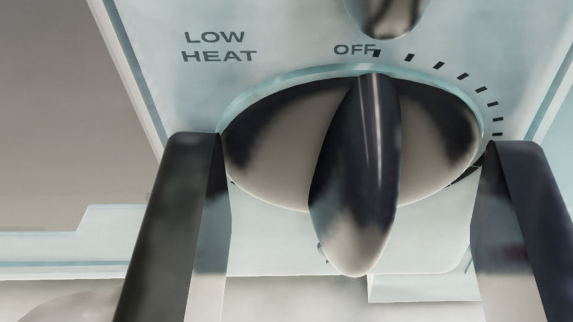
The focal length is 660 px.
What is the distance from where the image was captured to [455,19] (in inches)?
2.87

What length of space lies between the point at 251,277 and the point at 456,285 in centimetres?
5.5

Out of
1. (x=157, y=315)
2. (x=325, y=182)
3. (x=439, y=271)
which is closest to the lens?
(x=157, y=315)

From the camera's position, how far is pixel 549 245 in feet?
0.240

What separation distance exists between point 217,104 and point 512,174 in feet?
0.129

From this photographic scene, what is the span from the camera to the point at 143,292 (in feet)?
0.231

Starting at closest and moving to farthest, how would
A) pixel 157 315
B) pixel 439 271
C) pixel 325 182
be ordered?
1. pixel 157 315
2. pixel 325 182
3. pixel 439 271

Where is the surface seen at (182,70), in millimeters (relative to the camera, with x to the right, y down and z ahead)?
(-13, -11, 82)

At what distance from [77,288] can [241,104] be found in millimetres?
116

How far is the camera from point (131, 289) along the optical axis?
7.1 cm

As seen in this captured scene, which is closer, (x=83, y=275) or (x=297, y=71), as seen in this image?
(x=297, y=71)

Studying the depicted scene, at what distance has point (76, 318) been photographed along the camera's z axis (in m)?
0.071

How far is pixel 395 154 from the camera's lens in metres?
0.080

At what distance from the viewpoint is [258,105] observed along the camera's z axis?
86 millimetres

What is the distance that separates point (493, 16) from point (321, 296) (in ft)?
0.389

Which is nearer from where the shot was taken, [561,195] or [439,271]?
[561,195]

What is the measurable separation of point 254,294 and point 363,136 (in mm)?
108

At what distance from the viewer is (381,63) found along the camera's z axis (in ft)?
0.263

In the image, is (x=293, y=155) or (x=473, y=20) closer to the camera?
(x=473, y=20)

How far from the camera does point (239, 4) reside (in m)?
0.072

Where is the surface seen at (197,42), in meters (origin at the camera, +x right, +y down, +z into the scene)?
(-0.010, -0.014, 0.077)

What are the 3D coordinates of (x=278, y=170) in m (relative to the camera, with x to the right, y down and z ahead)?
(-0.001, 0.001, 0.097)
